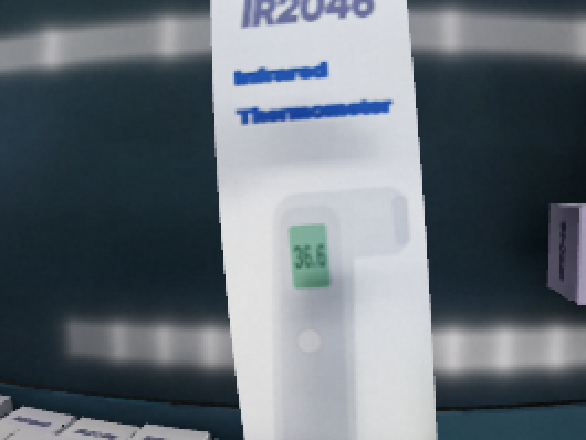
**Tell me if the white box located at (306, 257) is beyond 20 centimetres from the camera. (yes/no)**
No.

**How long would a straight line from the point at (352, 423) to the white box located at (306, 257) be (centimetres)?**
Around 4.2 centimetres, point to point.

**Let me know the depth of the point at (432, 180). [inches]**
Maybe 13.4 inches.

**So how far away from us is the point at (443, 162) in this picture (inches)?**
It's 13.3 inches away.

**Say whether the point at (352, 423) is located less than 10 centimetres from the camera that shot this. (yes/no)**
No.

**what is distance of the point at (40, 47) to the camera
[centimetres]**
37.4 centimetres or so.

